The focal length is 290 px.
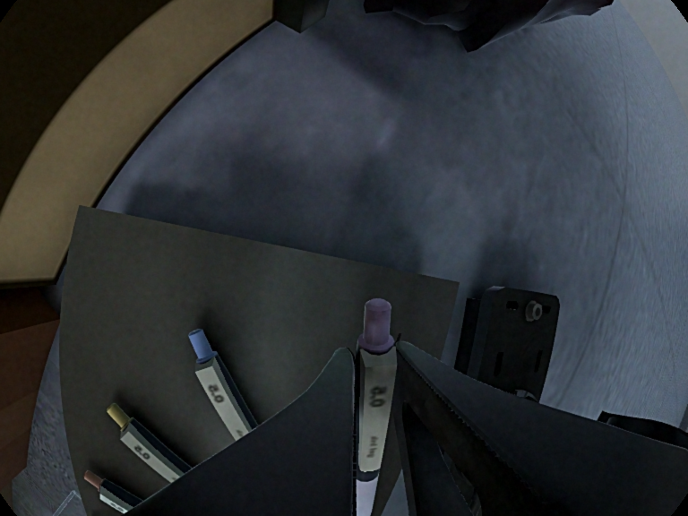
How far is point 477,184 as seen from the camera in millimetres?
174

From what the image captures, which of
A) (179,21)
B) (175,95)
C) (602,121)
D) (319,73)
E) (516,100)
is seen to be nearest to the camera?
(179,21)

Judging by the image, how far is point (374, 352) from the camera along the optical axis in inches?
2.54

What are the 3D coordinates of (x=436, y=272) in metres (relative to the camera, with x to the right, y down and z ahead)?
(0.055, 0.009, 0.165)

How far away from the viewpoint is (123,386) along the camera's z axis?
3.53 inches

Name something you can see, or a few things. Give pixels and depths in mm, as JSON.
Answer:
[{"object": "peach topped pen", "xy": [117, 491], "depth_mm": 78}]

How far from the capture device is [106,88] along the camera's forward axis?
0.08 meters

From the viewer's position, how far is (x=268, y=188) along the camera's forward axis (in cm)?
14.5

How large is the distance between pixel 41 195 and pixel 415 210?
198mm

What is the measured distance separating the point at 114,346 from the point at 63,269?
0.08m

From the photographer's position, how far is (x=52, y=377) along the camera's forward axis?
10.8 cm

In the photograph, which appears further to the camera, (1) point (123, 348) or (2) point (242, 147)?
(2) point (242, 147)

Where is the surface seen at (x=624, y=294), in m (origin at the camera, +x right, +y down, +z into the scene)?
(0.340, 0.044, 0.227)

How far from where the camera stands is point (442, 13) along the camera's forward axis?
0.13 m

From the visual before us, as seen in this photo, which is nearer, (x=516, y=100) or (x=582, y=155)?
(x=516, y=100)

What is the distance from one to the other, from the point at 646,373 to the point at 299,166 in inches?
23.61

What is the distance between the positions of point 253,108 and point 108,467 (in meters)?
0.21

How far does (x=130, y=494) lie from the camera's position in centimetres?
8.2
